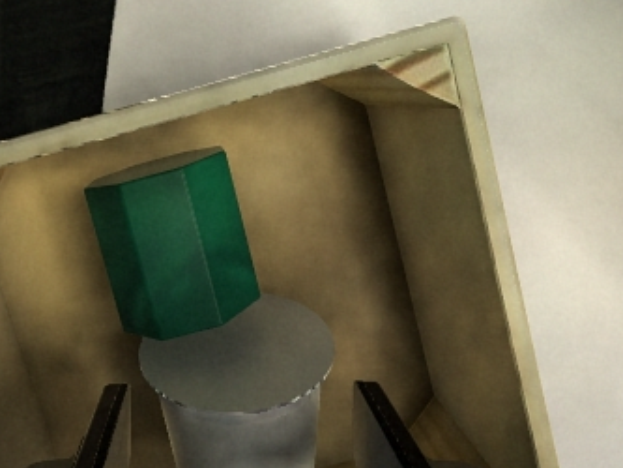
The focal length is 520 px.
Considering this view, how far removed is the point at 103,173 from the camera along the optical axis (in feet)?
0.479

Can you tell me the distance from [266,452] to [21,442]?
0.241 ft

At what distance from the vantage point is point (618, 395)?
205 mm

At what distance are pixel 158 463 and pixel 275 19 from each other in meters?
0.145

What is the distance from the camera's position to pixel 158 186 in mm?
114

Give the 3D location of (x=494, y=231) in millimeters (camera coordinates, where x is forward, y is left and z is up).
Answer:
(112, -34, 2)

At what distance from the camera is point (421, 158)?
13.0cm

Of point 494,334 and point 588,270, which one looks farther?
point 588,270

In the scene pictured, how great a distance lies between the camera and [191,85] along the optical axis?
14.9 centimetres

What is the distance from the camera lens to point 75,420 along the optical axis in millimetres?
165

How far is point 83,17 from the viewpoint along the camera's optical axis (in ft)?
2.567

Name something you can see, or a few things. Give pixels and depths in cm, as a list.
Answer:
- green block (191,199): 11.7 cm

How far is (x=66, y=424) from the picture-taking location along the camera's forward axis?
16.4 centimetres

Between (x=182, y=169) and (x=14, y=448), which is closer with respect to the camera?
(x=182, y=169)

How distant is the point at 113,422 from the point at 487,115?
136 mm

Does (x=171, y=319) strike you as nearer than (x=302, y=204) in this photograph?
Yes

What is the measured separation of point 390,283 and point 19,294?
0.377ft

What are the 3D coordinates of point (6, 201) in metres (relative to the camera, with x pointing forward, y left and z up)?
(0.142, 0.092, 0.009)
